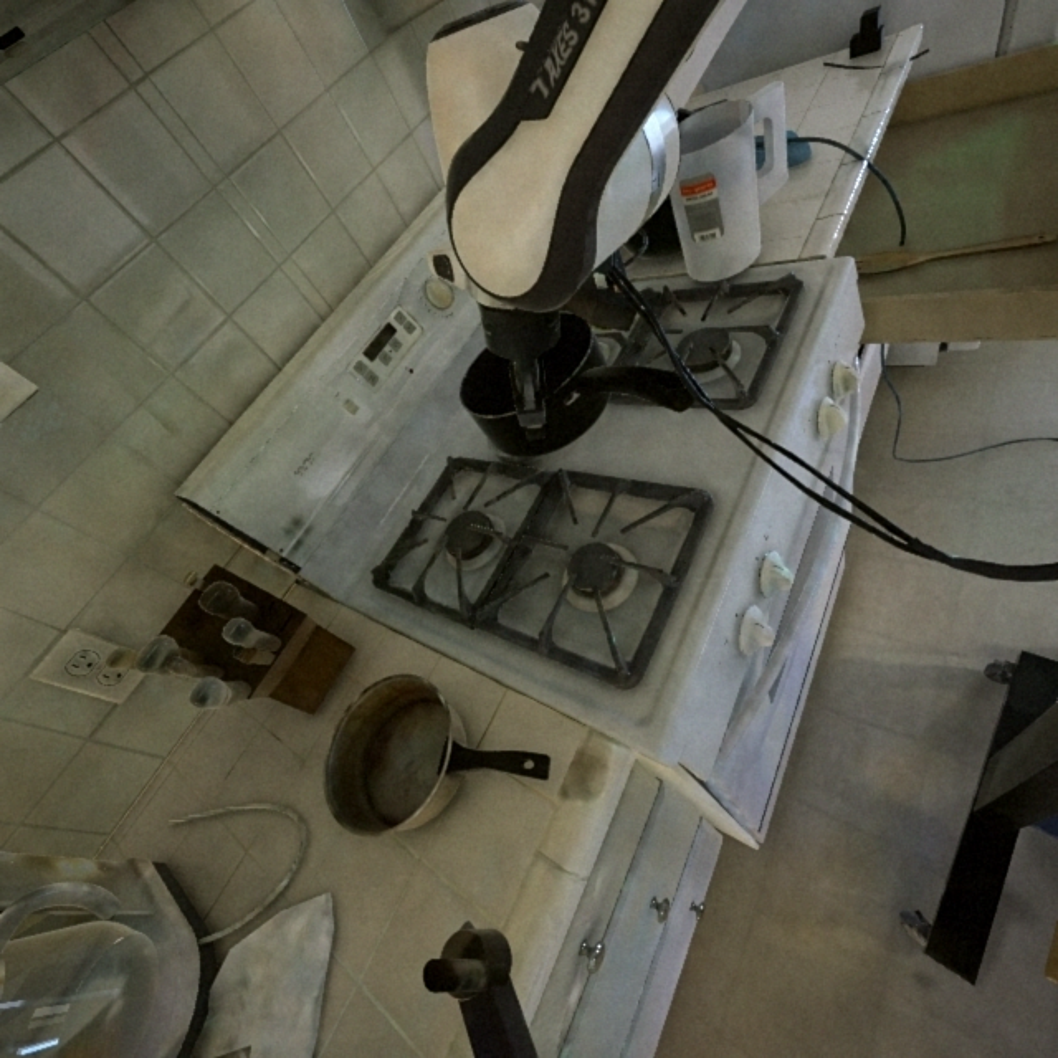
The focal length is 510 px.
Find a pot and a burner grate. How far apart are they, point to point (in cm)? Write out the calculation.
Pot: at (381, 754), depth ≈ 61.2 cm
Burner grate: at (787, 286), depth ≈ 76.1 cm
Offset across the image ≈ 84.4 cm
Depth offset = 76.1 − 61.2 = 14.9 cm
Total distance = √(offset across the image² + depth offset²) = √(84.4² + 14.9²) = 85.7 cm
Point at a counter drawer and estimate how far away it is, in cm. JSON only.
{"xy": [615, 977], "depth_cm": 65.0}
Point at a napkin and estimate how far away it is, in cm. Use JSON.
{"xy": [285, 974], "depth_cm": 50.7}
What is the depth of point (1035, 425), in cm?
141.5
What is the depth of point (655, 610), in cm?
56.6
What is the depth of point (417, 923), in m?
0.494
